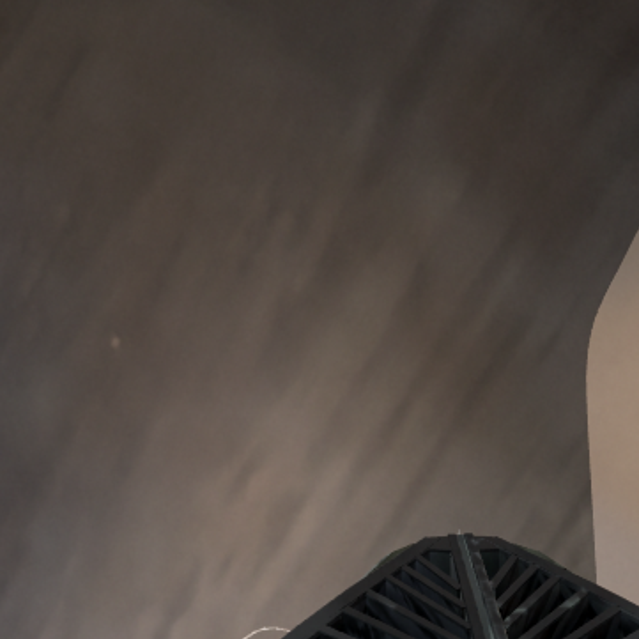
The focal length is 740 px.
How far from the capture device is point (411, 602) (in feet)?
0.25

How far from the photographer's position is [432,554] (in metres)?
0.09

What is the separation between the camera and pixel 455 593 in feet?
0.25

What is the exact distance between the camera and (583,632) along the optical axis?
0.225 ft

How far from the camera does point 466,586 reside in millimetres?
77

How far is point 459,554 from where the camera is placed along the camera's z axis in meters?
0.08

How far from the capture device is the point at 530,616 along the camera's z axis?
73 mm

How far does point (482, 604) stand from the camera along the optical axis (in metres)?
0.07
